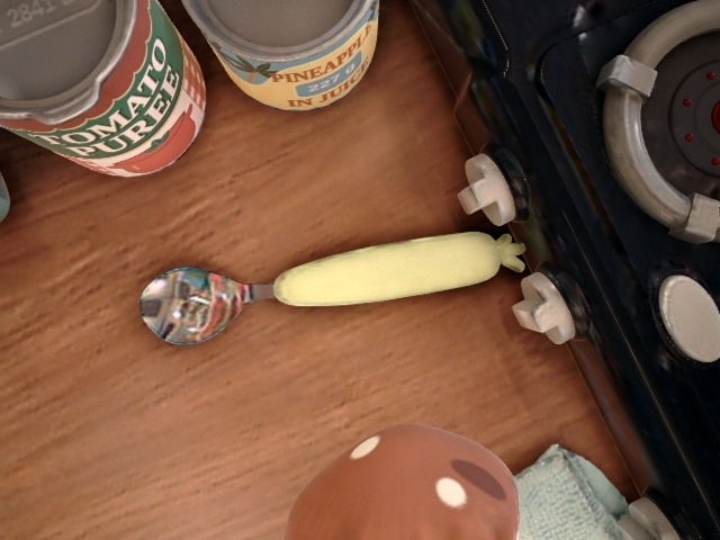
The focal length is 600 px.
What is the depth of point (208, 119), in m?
0.246
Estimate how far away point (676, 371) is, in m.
0.199
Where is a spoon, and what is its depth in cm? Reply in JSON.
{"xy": [192, 311], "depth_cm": 24.0}
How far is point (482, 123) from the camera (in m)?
0.214
